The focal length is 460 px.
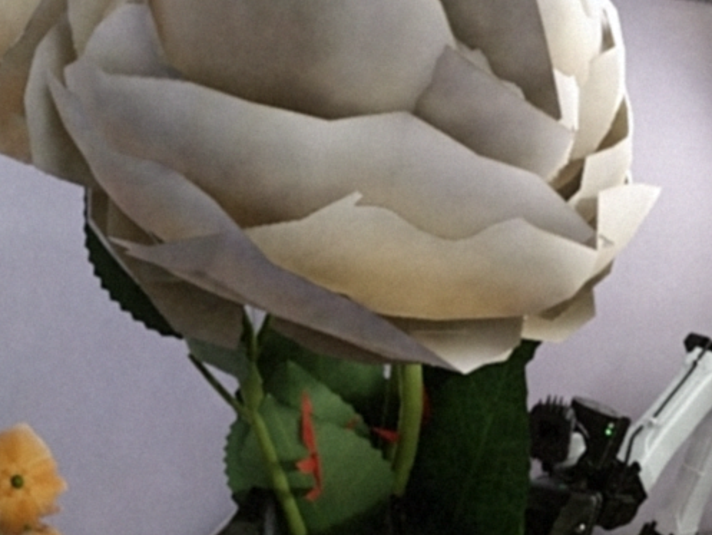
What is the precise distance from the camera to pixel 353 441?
0.078 m

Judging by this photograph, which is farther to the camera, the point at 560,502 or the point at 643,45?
the point at 643,45

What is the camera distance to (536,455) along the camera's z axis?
0.326 metres

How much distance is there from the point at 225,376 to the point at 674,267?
82.4 centimetres

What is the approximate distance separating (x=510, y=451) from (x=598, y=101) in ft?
0.169

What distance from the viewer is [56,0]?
0.054 m

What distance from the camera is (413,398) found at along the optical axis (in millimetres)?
78

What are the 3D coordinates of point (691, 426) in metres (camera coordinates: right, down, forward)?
(0.394, 0.178, 0.413)

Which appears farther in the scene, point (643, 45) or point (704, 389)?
point (643, 45)

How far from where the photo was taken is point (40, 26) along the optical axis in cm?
5.6

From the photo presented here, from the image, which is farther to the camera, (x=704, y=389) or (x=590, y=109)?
(x=704, y=389)

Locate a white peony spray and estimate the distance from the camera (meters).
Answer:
(302,42), 0.025 meters

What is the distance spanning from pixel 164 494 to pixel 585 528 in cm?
62.0

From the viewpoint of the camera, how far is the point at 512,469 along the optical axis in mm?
64

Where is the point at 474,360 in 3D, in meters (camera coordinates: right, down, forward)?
(0.009, 0.007, 0.033)

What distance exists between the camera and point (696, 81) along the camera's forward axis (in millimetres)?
596

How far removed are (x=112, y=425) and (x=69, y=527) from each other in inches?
6.19

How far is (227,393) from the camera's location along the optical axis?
79 millimetres
